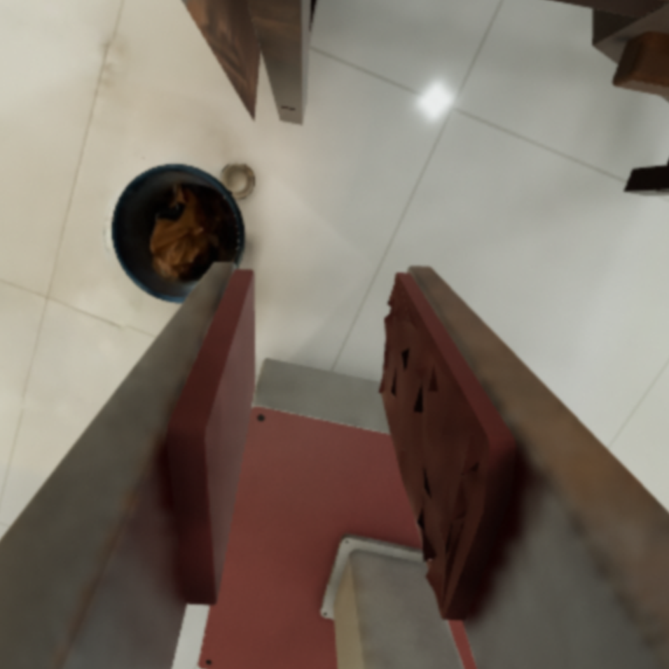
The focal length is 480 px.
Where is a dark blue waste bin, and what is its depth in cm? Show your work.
Location: (156, 222)
Edges: (120, 264), (232, 194)
Span in the image = √((232 - 120)² + (264 - 194)²) = 132 px
True span ≈ 21.9 cm
Distance from the camera = focal length · true span / span in the image = 480 · 21.9 / 132 = 79.6 cm
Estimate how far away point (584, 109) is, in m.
0.888
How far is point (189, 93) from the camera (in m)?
0.927
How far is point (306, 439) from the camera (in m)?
0.788
